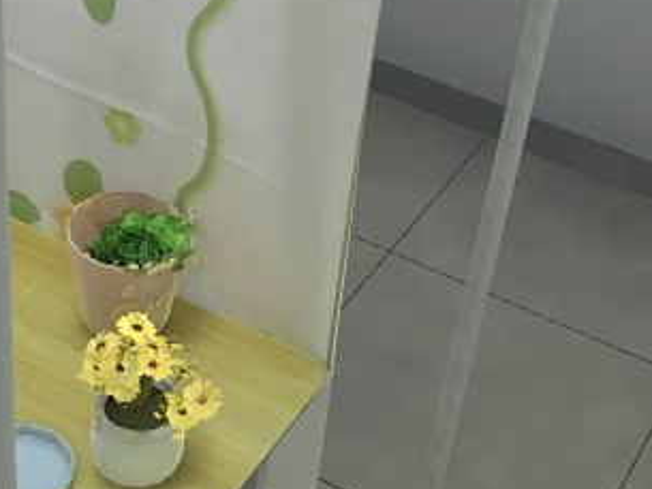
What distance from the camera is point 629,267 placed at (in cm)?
303.3

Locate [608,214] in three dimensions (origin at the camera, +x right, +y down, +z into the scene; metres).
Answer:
(0.584, -0.062, 3.161)

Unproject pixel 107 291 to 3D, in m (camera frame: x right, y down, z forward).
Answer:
(-0.230, 0.050, 1.580)

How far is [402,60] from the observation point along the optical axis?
131.95 inches

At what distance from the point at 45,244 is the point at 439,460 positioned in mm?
525

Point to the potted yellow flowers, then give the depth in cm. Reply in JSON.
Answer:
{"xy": [125, 440], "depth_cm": 145.3}

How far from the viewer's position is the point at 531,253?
3035mm

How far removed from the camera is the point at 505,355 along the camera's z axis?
9.169 ft

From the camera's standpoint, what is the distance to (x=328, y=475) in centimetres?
252.0

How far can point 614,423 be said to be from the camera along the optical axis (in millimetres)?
2691

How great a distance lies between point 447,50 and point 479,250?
5.807 ft

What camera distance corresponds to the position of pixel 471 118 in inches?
131.16

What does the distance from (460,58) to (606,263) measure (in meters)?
0.568

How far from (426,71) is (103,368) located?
2.050 meters

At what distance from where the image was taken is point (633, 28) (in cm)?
304.0

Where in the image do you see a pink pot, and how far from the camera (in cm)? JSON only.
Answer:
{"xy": [116, 250], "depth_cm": 161.1}
